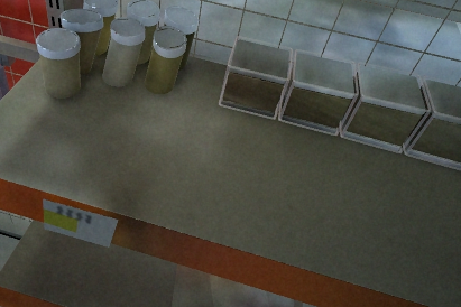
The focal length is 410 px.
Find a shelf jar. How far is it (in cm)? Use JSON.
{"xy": [164, 68], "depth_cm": 53.7}
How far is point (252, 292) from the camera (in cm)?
66.3
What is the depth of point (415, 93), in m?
0.514
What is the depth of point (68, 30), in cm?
51.7
